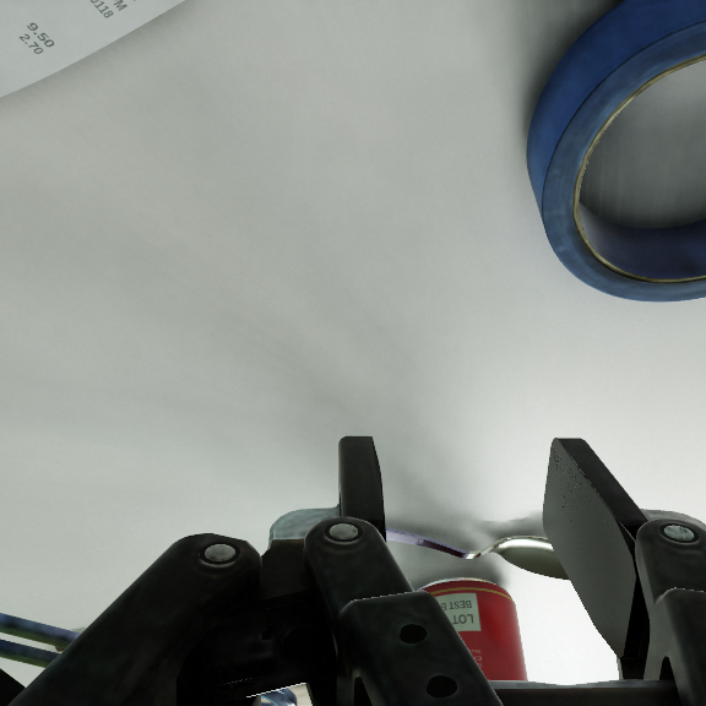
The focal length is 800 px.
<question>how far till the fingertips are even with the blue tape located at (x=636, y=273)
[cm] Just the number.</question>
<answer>8.8</answer>
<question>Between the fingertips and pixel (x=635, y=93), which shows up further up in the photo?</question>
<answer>Pixel (x=635, y=93).</answer>
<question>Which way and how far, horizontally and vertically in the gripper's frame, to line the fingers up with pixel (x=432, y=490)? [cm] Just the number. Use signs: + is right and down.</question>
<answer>2.3, 10.5</answer>
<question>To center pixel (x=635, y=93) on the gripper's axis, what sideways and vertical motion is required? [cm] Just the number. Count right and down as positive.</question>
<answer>5.1, -7.7</answer>
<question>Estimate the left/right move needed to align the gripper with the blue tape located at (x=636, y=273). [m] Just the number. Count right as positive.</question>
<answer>0.069</answer>
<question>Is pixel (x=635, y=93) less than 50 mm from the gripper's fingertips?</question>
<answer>Nope.</answer>
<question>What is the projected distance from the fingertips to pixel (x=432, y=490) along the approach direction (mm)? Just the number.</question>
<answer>190</answer>
